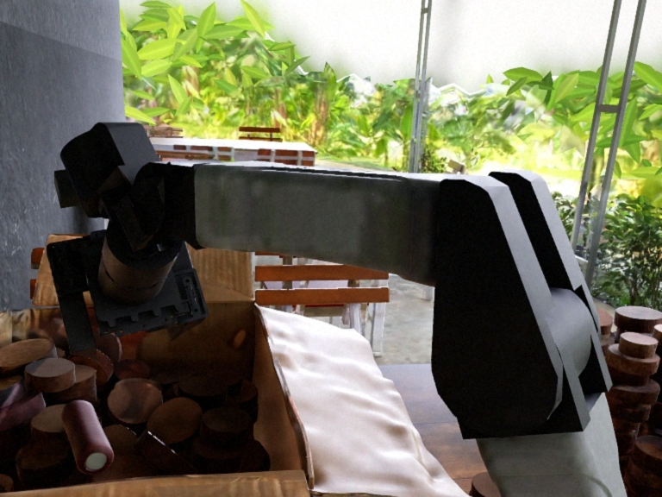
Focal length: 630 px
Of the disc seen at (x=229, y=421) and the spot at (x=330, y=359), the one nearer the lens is the disc seen at (x=229, y=421).
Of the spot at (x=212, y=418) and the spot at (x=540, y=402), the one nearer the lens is the spot at (x=540, y=402).
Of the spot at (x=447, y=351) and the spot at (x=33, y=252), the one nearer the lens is the spot at (x=447, y=351).
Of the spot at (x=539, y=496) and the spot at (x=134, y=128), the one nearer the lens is the spot at (x=539, y=496).
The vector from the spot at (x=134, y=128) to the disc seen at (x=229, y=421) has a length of 33 cm.
